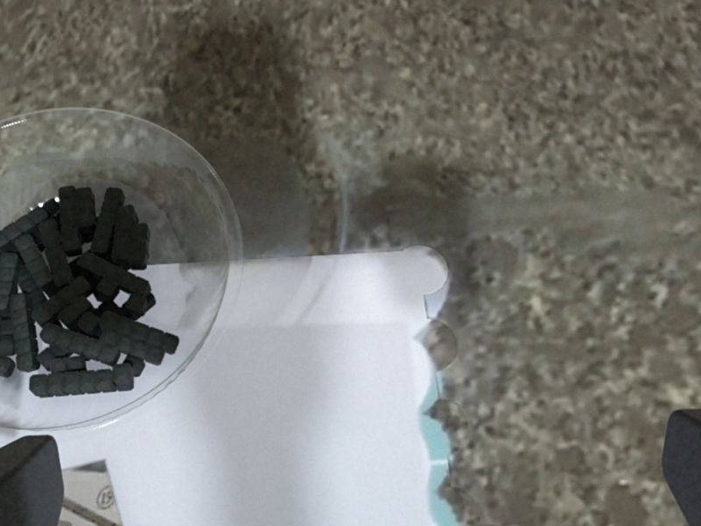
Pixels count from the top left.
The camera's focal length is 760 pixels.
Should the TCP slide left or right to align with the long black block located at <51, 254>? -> Left
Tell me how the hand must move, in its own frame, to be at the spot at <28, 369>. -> 13.1 centimeters left, then 8.4 centimeters down, then 23.7 centimeters forward
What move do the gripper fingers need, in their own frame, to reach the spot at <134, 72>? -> 9.5 centimeters left, then 4.5 centimeters up, then 36.9 centimeters forward
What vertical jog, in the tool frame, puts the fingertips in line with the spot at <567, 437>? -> 11.4 centimeters down
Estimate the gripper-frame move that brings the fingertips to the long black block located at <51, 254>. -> 12.4 centimeters left, then 3.6 centimeters down, then 26.9 centimeters forward
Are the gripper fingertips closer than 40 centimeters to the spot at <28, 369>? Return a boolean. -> True
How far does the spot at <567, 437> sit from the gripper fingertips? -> 27.3 centimeters
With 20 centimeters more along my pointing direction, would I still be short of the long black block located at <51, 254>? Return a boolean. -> True
